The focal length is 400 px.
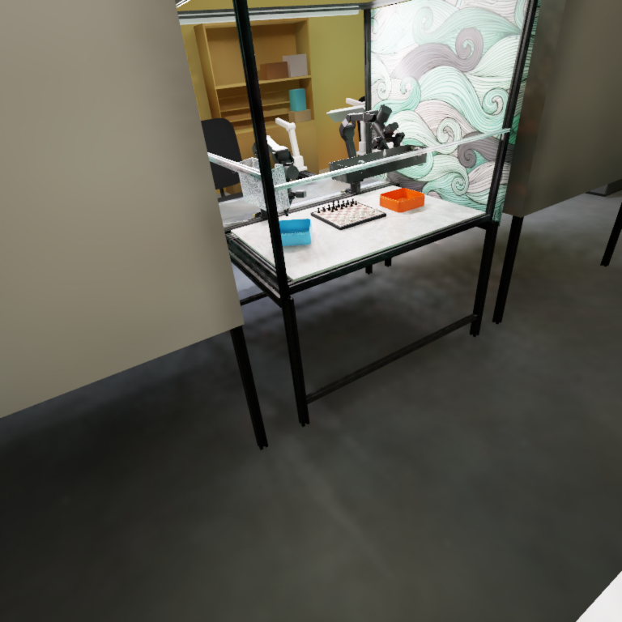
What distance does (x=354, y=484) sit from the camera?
5.331 feet

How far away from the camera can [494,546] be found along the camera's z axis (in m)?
1.383

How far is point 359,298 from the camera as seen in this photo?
2.846m

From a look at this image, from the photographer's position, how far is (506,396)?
1953 millimetres

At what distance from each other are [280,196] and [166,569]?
1384mm

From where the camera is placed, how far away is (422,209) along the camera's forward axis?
2.094 metres

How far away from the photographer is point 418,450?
173.5 centimetres

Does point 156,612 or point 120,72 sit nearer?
point 120,72

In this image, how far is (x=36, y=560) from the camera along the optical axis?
147.8 centimetres

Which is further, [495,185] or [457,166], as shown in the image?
[457,166]

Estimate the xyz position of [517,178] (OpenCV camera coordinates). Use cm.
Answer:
(104.9, -67.1, 200.5)

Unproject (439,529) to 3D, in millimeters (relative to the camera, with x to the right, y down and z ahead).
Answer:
(469, 798, 1447)

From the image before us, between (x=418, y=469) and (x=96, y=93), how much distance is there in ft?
5.518

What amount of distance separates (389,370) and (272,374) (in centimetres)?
65.6

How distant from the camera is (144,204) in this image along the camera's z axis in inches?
43.21

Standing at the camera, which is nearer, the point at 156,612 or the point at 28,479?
the point at 156,612

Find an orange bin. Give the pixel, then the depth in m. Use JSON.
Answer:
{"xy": [402, 196], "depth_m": 2.263}

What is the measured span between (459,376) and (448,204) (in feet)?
3.015
